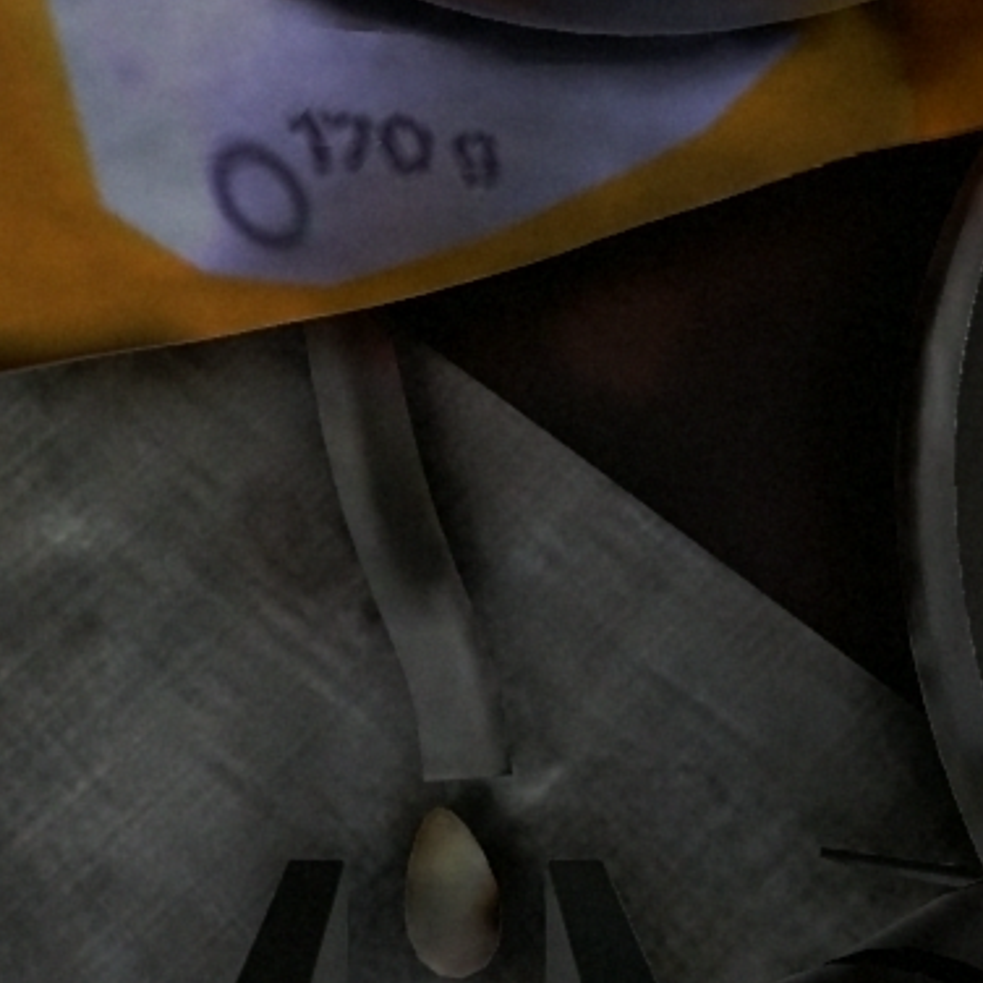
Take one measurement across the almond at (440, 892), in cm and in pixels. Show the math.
Actual size ≈ 1.2 cm
Endpoints: (405, 892), (499, 892)
Size in pixels = 499 − 405 = 94 px
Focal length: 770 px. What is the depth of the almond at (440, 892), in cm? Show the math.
Distance from the camera = focal length × actual size ÷ size in pixels = 770 × 1.2 ÷ 94 = 9.8 cm
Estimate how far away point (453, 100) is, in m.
0.09
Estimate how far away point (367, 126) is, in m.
0.08
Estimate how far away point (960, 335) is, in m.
0.10
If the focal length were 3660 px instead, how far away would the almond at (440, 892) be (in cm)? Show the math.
Distance from the camera = focal length × actual size ÷ size in pixels = 3660 × 1.2 ÷ 94 = 46.7 cm
